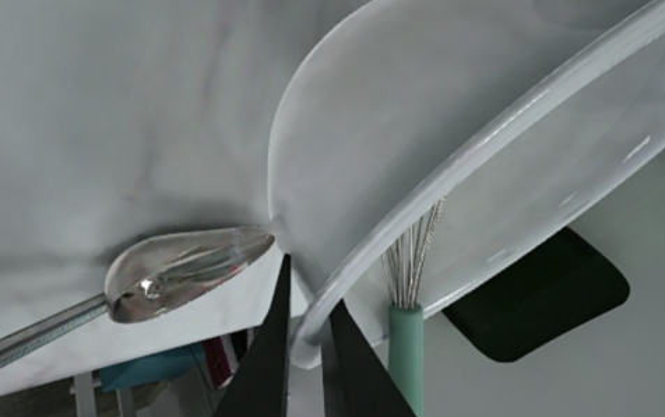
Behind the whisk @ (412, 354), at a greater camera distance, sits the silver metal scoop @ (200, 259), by 12.8 cm.
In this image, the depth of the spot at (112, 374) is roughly 140.2 cm.
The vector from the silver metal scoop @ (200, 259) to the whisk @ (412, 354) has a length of 23.9 cm.
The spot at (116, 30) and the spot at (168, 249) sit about 16.4 cm from each other.
